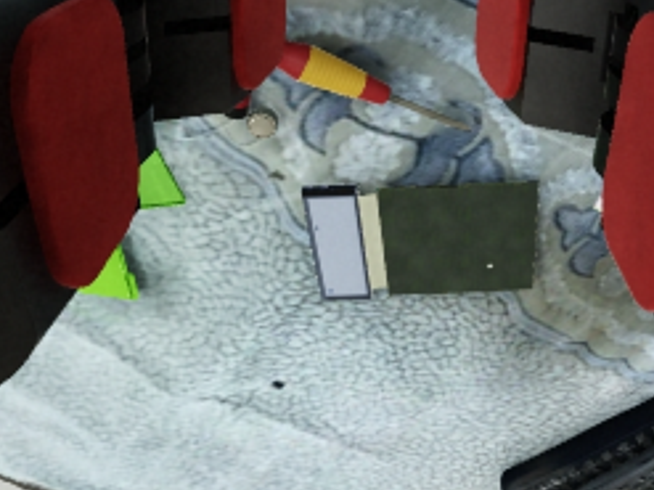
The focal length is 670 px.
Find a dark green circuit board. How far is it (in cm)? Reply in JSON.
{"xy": [366, 231], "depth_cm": 27.5}
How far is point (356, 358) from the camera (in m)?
0.321
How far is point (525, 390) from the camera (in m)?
0.336
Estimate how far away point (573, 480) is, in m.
0.351
